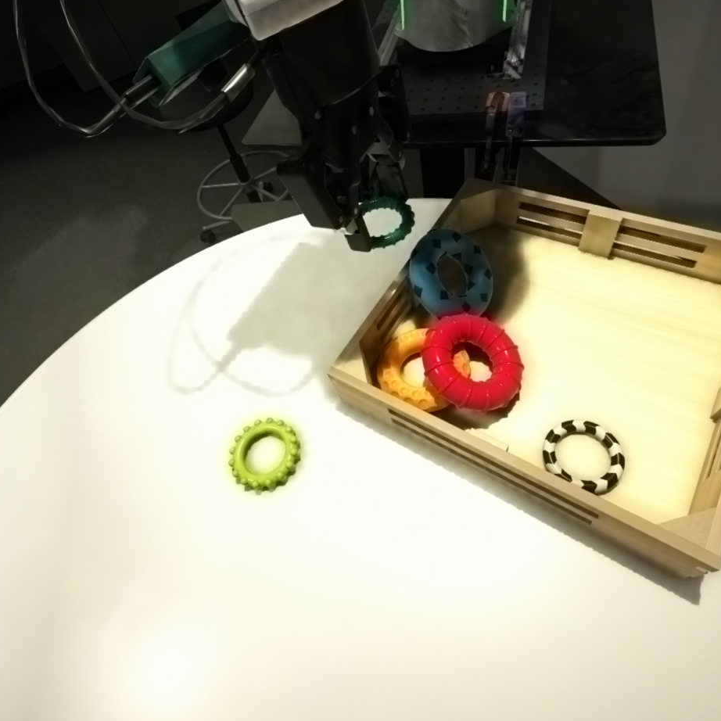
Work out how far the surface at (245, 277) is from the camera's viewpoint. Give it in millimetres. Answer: 555
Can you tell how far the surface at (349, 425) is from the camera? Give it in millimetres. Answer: 421
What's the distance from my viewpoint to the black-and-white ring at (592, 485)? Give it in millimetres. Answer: 339
